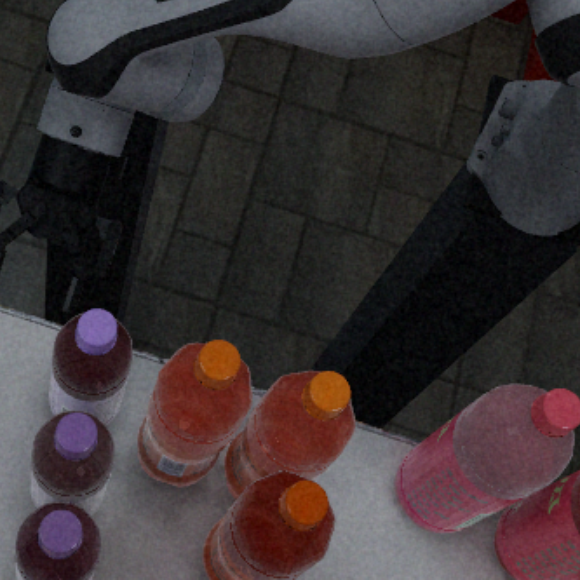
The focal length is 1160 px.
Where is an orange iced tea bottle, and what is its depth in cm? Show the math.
Pixel: (180, 445)
Edge pixels: (149, 398), (235, 435)
Size in the image = sqrt((235 - 149)**2 + (435 - 398)**2) = 94 px
True size ~ 7.2 cm
Depth = focal length * true size / size in the image = 1160 * 7.2 / 94 = 88.9 cm
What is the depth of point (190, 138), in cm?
291.1
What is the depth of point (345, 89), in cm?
303.7
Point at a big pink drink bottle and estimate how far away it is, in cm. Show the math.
Pixel: (458, 481)
Edge pixels: (451, 418), (510, 504)
Size in the image = sqrt((510 - 451)**2 + (504 - 418)**2) = 104 px
True size ~ 8.0 cm
Depth = focal length * true size / size in the image = 1160 * 8.0 / 104 = 89.2 cm
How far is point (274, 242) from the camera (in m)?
2.827
